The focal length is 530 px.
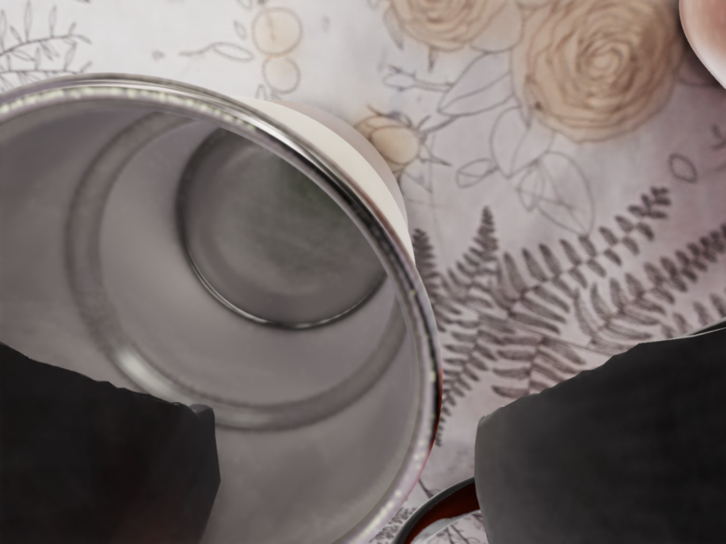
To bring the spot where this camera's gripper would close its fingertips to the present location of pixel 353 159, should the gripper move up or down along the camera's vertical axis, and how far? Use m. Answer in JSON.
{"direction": "up", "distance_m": 0.036}

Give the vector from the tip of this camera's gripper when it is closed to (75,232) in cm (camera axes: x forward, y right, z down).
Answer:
(3.5, -5.5, -2.5)

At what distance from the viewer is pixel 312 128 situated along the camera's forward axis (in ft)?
0.28

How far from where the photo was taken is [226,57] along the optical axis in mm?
136

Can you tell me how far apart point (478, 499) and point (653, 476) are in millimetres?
45

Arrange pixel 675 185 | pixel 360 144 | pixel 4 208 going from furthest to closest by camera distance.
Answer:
pixel 675 185
pixel 360 144
pixel 4 208

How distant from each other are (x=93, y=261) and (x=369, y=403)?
6.6cm

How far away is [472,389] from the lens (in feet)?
0.53

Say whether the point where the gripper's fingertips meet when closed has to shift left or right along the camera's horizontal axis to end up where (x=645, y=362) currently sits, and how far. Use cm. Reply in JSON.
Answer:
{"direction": "right", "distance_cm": 2.1}

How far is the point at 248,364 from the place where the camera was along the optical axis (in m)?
0.14

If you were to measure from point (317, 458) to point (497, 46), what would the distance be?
0.10 meters

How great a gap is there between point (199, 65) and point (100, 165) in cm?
4.9

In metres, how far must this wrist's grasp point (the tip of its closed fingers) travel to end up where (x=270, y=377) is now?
0.06

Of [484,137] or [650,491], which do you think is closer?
[650,491]

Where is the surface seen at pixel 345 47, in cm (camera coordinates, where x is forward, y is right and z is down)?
(13.3, -0.4, -5.7)

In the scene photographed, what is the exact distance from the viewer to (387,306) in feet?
0.40

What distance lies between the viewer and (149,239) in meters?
0.14

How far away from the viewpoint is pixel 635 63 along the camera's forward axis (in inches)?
5.05

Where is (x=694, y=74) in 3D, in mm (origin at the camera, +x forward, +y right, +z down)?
(128, 81, -48)

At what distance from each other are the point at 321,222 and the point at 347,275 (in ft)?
0.06

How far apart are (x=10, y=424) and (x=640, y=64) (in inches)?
5.67

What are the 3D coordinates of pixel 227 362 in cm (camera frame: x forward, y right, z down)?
(13.6, -3.5, 2.4)

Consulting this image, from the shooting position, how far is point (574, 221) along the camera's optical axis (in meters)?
0.14

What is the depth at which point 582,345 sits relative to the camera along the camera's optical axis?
15.4 centimetres

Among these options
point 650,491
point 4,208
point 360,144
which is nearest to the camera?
point 650,491

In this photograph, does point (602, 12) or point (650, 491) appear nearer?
point (650, 491)
